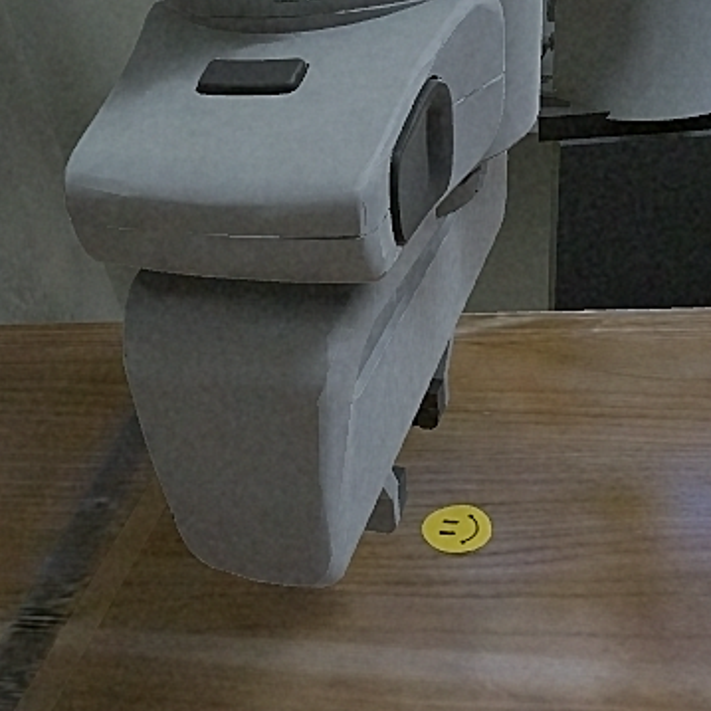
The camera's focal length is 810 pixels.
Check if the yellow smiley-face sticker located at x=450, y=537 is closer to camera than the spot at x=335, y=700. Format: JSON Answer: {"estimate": false}
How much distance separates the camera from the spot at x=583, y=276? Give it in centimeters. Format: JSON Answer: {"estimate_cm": 67.0}
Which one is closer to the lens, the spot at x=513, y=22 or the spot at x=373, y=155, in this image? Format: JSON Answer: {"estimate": "spot at x=373, y=155"}
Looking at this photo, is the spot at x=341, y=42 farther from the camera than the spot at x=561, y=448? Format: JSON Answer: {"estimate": false}
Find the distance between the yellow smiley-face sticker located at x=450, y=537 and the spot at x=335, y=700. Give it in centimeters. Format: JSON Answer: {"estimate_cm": 7.9}
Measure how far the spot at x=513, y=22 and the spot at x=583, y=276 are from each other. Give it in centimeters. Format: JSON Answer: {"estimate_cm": 51.4}
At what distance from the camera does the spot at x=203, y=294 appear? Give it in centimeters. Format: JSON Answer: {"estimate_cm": 16.2}
